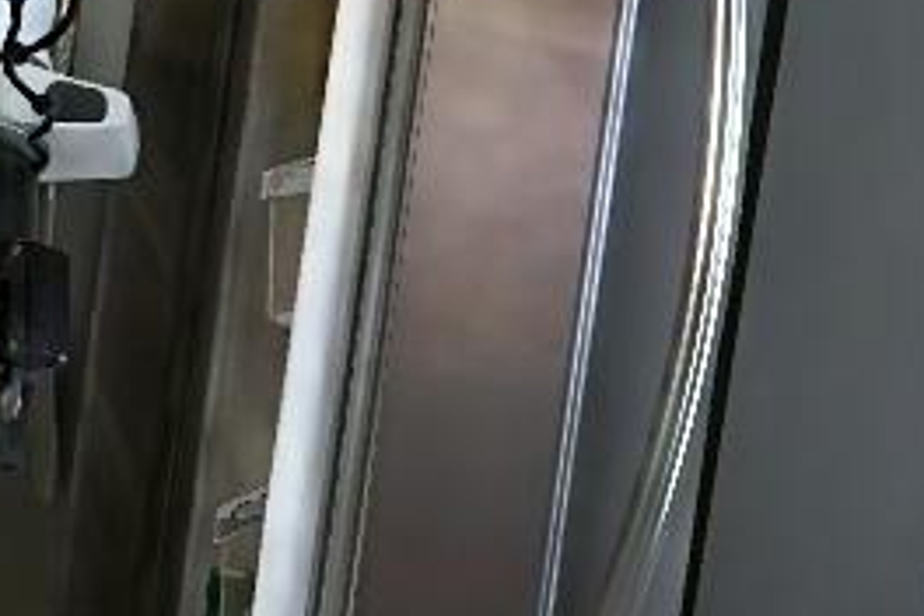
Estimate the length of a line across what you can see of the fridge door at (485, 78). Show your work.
Real size ~ 20.9 cm
Edge pixels: (329, 56), (752, 117)
Size in pixels = sqrt((752 - 329)**2 + (117 - 56)**2) = 427 px
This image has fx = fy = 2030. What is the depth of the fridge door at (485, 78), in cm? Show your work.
Depth = focal length * real size / size in pixels = 2030 * 20.9 / 427 = 99.4 cm
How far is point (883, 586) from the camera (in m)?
1.215
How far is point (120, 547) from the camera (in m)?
1.744
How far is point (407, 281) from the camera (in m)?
0.947
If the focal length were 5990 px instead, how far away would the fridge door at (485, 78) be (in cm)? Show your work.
Depth = focal length * real size / size in pixels = 5990 * 20.9 / 427 = 293.2 cm
